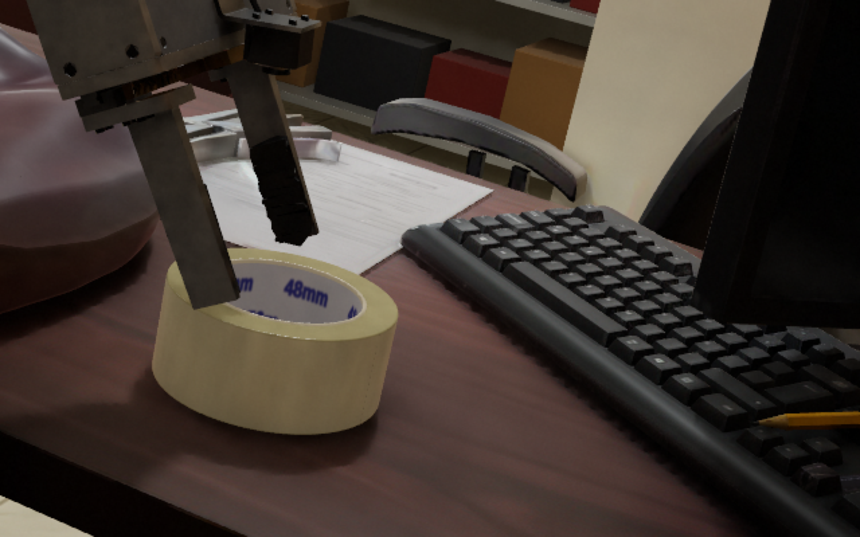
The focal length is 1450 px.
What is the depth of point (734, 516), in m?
0.670
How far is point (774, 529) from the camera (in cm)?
64.6
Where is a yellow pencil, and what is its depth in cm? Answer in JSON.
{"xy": [820, 423], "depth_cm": 69.6}
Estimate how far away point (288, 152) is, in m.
0.672
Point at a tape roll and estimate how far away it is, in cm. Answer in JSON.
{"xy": [274, 359], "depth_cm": 63.5}
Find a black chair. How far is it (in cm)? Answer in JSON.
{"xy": [488, 136], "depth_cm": 172.7}
